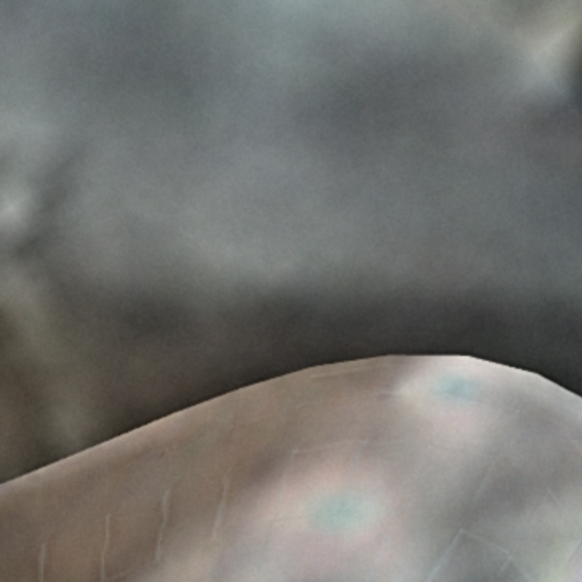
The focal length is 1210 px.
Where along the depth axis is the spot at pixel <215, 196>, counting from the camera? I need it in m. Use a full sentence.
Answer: The spot at pixel <215, 196> has a depth from the camera of 0.127 metres.
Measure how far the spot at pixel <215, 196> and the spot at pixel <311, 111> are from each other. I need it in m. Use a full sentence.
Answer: The distance of the spot at pixel <215, 196> from the spot at pixel <311, 111> is about 0.013 metres.
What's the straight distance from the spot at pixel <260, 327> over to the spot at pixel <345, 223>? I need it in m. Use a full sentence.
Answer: A string stretched from the spot at pixel <260, 327> to the spot at pixel <345, 223> would measure 0.014 metres.
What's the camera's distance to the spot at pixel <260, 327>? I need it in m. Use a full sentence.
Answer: From where the picture was taken, the spot at pixel <260, 327> is about 0.127 metres away.
